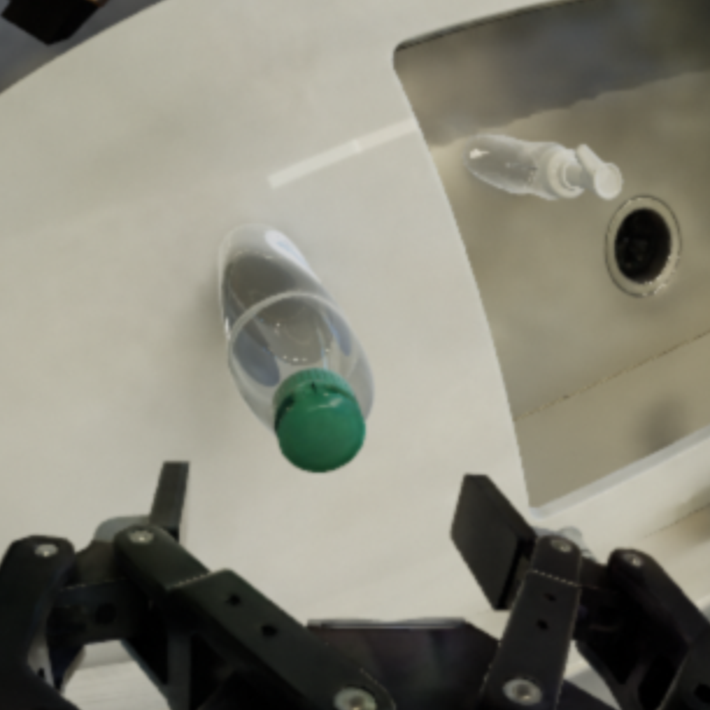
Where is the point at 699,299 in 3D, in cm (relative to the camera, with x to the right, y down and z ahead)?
(44.1, -8.9, 67.1)

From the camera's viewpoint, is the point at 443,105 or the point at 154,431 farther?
the point at 443,105

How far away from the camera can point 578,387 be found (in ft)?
2.213

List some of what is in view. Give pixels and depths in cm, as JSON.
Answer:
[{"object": "bottle", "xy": [264, 306], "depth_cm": 21.5}]

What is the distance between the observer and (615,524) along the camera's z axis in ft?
1.782

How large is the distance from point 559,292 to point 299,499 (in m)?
0.373

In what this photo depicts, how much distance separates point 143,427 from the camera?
0.409 meters

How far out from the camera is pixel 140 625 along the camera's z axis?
0.101m

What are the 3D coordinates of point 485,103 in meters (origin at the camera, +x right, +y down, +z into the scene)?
(0.136, -0.247, 0.542)

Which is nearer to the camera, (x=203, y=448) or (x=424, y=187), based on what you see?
(x=424, y=187)

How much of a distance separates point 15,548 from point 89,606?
0.018m

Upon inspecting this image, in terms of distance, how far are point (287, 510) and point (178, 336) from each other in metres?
0.169

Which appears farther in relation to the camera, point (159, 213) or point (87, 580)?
point (159, 213)

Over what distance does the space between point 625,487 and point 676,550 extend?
0.099 metres

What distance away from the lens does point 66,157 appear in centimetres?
33.4

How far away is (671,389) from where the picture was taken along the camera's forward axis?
617 mm

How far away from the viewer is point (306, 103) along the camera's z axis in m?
0.357

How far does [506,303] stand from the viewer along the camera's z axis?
620 millimetres
